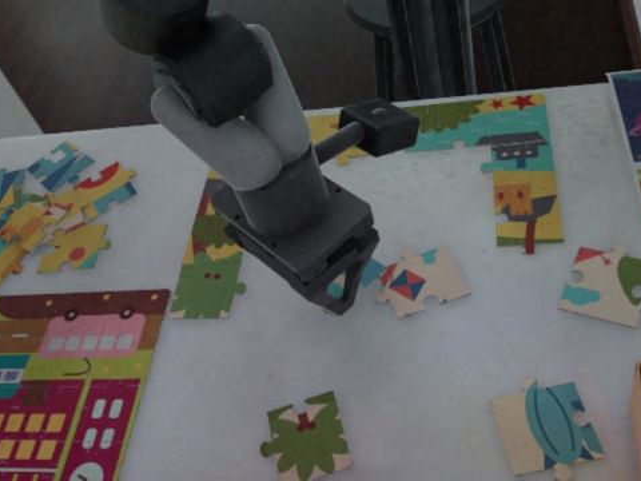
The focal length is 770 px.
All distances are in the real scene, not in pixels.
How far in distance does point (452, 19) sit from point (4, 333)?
672 mm

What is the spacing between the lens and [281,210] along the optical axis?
0.476 metres

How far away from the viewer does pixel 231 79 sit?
433 millimetres

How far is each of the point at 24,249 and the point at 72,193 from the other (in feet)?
0.242

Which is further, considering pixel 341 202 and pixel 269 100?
pixel 341 202

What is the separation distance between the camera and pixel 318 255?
478 millimetres

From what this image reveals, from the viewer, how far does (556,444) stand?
496 millimetres

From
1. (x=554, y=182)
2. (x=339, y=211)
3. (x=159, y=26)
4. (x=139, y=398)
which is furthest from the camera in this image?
(x=554, y=182)

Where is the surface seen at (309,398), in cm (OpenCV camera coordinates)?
(-0.8, 11.4, 55.6)

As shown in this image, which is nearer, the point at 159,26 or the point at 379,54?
the point at 159,26

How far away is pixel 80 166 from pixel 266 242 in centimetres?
36.3

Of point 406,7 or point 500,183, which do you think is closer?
point 500,183

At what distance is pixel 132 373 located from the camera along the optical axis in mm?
604

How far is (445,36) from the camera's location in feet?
3.436

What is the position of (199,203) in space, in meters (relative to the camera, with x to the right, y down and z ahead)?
(-0.111, -0.034, 0.708)

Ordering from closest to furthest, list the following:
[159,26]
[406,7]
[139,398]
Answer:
[159,26] → [139,398] → [406,7]

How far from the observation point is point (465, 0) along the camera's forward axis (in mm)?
1006

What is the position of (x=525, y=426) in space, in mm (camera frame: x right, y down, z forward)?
(134, 122, 507)

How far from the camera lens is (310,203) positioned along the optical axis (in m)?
0.483

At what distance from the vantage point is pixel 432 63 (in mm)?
1066

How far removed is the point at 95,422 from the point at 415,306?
25.8 centimetres

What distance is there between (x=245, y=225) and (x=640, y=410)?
266mm

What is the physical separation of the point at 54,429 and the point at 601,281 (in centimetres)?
42.5
